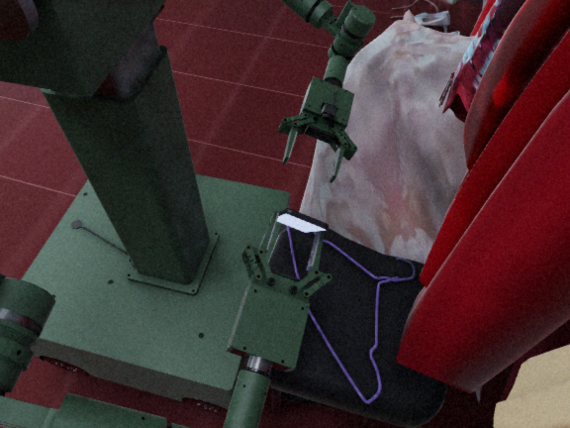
The estimated depth of the spot at (443, 239) from the camera is 54.2 centimeters.
The estimated depth of the purple wire hanger at (385, 277) from the camera is 86.9 centimeters.
The estimated depth of the spot at (219, 203) from the camera is 116.0 centimeters.
